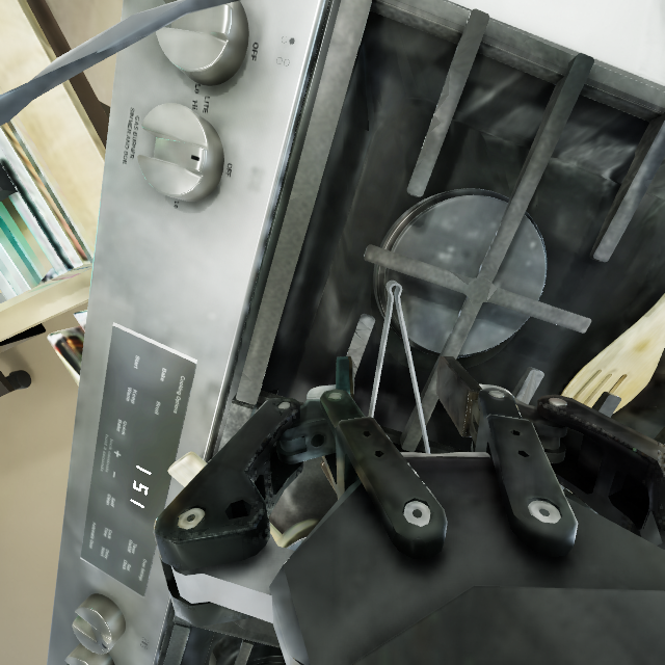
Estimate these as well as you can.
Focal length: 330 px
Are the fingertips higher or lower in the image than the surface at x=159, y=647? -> Higher
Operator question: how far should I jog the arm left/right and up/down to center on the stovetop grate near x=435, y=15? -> 0.022 m right, 0.175 m up
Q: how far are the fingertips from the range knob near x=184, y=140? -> 0.183 m
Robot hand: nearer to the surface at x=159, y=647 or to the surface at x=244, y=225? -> The surface at x=244, y=225
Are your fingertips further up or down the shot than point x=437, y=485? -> Up
